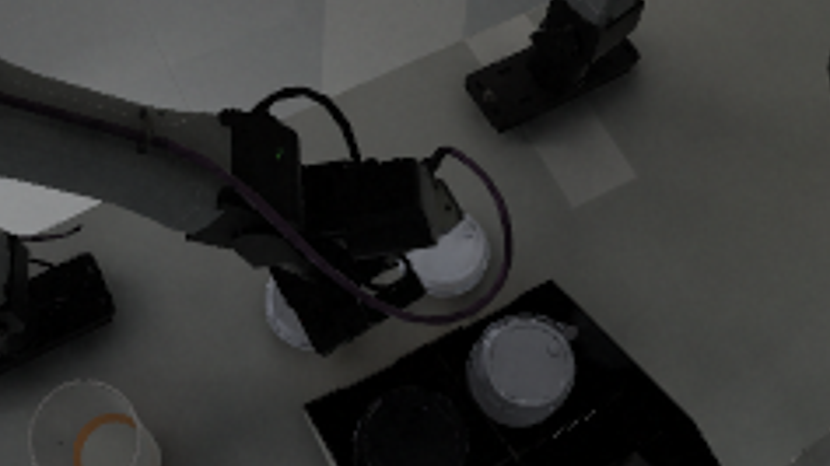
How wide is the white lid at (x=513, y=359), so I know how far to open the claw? 9.0 centimetres
